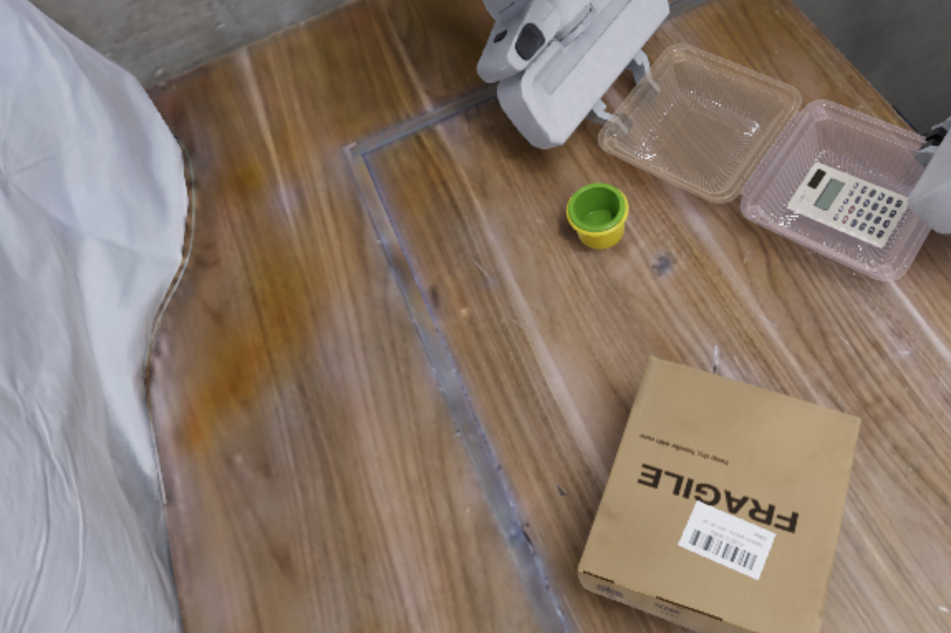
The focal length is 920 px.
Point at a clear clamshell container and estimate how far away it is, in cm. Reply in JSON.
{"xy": [729, 141], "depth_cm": 85.7}
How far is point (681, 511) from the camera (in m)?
0.599
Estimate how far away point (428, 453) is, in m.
0.749
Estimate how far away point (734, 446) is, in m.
0.617
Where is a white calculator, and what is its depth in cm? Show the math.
Pixel: (883, 207)
Opposite edges: (802, 183), (896, 223)
Size in the image = √((896 − 802)² + (223 − 183)²) = 102 px
Actual size ≈ 8.5 cm
Distance from the camera = focal length × actual size / size in the image = 920 × 8.5 / 102 = 76.7 cm
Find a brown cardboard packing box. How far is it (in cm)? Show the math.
Pixel: (695, 516)
Opposite edges: (690, 629), (770, 389)
Size in the image = √((770 − 690)² + (629 − 389)²) = 253 px
Actual size ≈ 16.5 cm
Distance from the camera = focal length × actual size / size in the image = 920 × 16.5 / 253 = 60.0 cm
